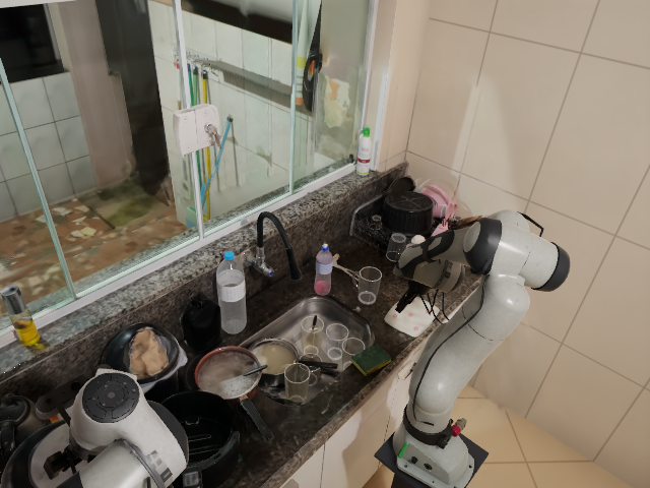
Q1. Which is closest to the camera between the copper red saucepan located at (237, 391) and the black round container located at (415, 219)?
A1. the copper red saucepan

Q2. Along the viewing direction, how far away is the clear water bottle located at (233, 322)?
A2. 1.64 meters

Q3. Along the viewing direction, how far away is the glass located at (333, 352)?
A3. 1.77 meters

Q4. Identify whichever of the white window lock located at (196, 130) and the faucet located at (260, 253) lies farther from the camera.
A4. the faucet

Q5. How much farther away does the surface at (410, 197) sit than the surface at (247, 275)?
A5. 0.33 meters

Q6. Between the surface at (54, 439) and the surface at (449, 238), which is at greater depth?
A6. the surface at (449, 238)

Q7. Estimate how far from the lens the surface at (221, 410) is.
A7. 1.36 meters

Q8. Estimate the camera's range to the surface at (453, 273).
A8. 1.36 meters

